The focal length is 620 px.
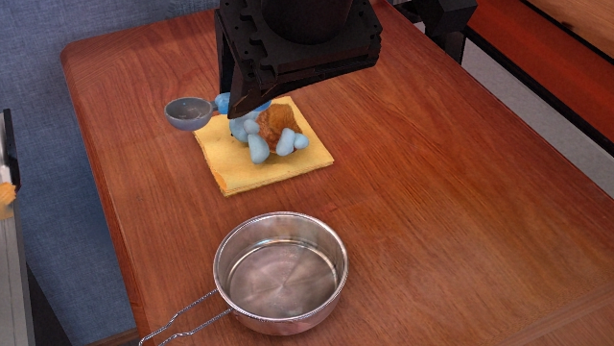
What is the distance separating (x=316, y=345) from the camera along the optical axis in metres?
0.43

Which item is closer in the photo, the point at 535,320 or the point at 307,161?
the point at 535,320

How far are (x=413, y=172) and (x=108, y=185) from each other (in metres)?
0.27

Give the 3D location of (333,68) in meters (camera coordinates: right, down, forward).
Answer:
(0.018, -0.071, 0.420)

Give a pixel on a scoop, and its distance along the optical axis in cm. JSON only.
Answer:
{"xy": [190, 117], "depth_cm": 48.0}

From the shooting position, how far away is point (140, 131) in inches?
23.63

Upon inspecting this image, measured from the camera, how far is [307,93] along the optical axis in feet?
2.09

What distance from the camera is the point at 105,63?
26.95 inches

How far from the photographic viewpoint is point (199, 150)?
0.58 metres

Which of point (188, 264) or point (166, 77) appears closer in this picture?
point (188, 264)

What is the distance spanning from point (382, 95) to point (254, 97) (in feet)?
0.70

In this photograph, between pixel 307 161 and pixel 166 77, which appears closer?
pixel 307 161

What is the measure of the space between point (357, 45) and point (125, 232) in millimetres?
248

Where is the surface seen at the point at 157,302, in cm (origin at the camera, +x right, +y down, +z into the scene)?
(-11.1, 9.6, 45.8)

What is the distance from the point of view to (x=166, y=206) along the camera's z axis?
52.8cm

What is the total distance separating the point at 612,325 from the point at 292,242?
0.789 ft

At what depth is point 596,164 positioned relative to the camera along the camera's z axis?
1.46m

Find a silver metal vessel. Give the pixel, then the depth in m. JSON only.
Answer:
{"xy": [294, 267], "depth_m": 0.477}

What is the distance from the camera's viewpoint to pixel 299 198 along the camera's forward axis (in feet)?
1.74
